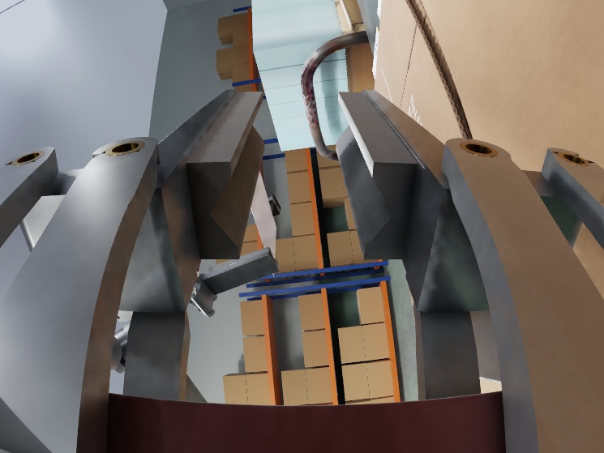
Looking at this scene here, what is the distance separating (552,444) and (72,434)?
0.077 feet

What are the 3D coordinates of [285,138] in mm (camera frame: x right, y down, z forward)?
(-51, -280, 1201)

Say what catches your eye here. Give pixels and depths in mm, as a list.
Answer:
- trolley (325, 47): 780 mm

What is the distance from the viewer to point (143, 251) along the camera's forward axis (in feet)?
0.175

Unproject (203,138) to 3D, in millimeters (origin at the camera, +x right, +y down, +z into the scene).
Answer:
(-19, -17, 72)

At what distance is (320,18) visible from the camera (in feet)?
2.797

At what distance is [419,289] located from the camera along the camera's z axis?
6.0 cm

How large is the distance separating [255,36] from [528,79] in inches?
34.39

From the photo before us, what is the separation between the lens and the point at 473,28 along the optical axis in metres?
0.137

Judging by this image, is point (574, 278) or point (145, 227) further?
point (145, 227)

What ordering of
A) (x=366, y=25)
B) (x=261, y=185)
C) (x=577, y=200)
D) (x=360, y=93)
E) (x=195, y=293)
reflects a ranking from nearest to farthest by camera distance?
(x=577, y=200)
(x=360, y=93)
(x=195, y=293)
(x=261, y=185)
(x=366, y=25)

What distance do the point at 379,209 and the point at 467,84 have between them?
0.400 ft

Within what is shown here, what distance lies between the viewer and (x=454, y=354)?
0.053 metres

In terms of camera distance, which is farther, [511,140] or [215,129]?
[511,140]

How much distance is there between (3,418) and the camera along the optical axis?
0.59 inches

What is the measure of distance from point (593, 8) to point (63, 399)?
0.117 meters

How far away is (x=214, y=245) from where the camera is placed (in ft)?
0.226

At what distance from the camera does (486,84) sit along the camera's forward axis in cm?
13.9
